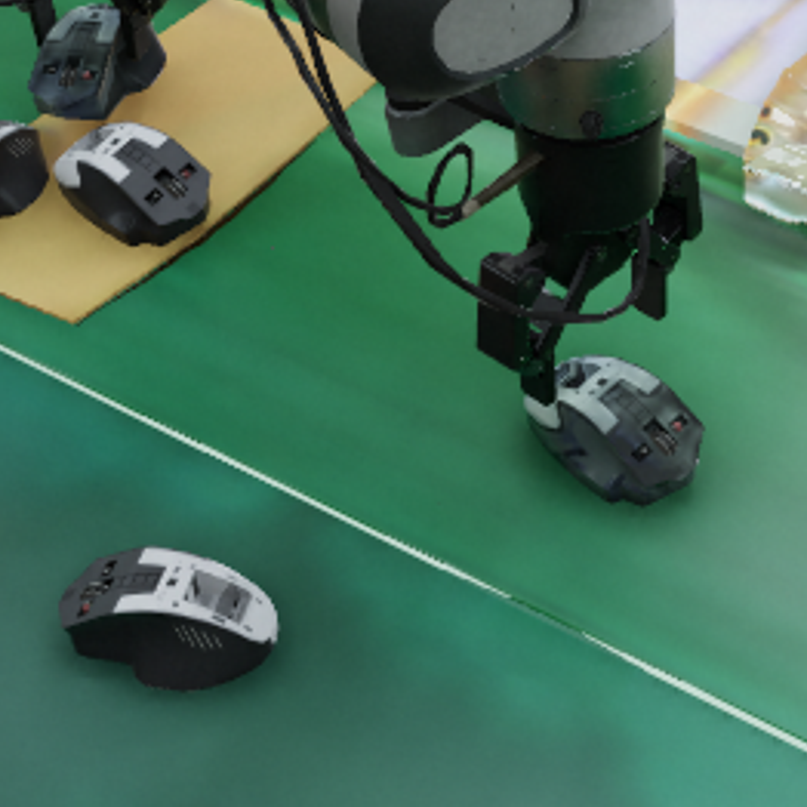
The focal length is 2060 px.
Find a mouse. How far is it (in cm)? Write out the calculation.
Position in the image: (93, 72)
Edge pixels: (43, 42), (141, 91)
Size in pixels = sqrt((141 - 43)**2 + (91 - 42)**2) = 110 px
Real size ~ 7.0 cm
Distance from the camera = focal length * real size / size in pixels = 2060 * 7.0 / 110 = 131.1 cm
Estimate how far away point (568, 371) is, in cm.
121.4
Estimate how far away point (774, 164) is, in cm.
132.3
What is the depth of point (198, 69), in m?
1.467
